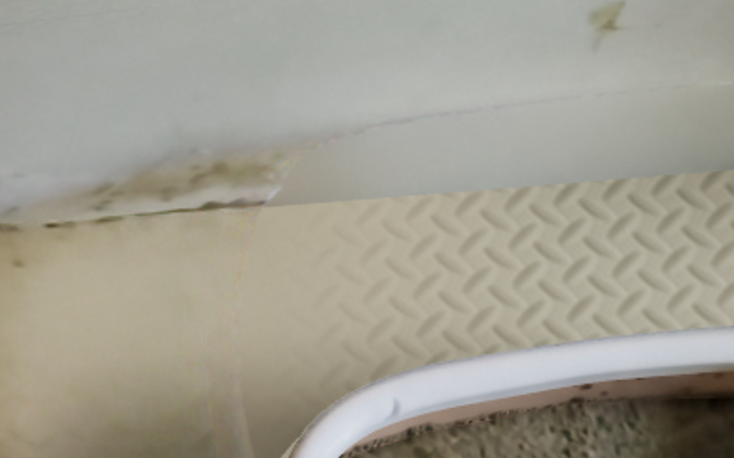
estimated depth of the surface at [129, 362]:
2.55 meters.
measured depth of the surface at [500, 280]:
2.58 meters.
range to the surface at [140, 326]:
2.56 meters.
camera-to-surface at [425, 345] distance:
2.55 meters.
